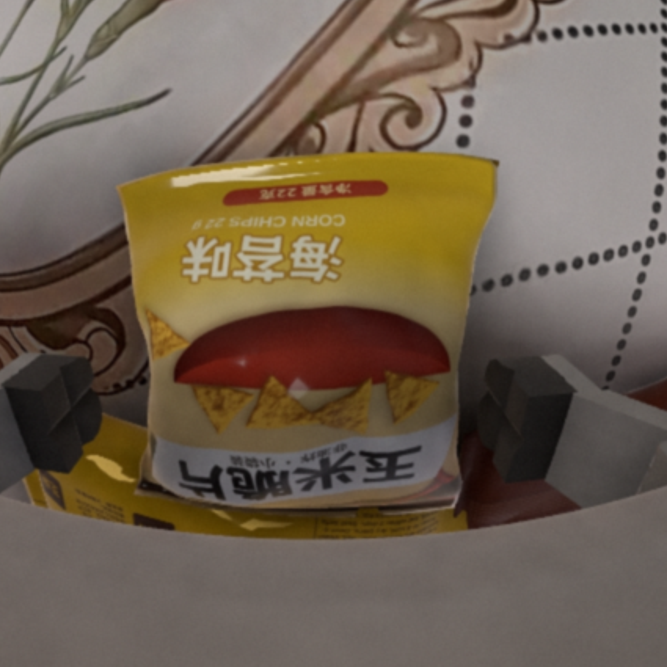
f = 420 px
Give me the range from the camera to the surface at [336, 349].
It's about 67 millimeters away.

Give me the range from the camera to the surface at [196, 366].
It's about 69 millimeters away.

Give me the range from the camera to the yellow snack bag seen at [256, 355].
It's about 68 millimeters away.

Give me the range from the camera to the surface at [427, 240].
It's about 76 millimeters away.

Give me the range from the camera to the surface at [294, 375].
It's about 67 millimeters away.

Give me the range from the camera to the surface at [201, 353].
It's about 69 millimeters away.

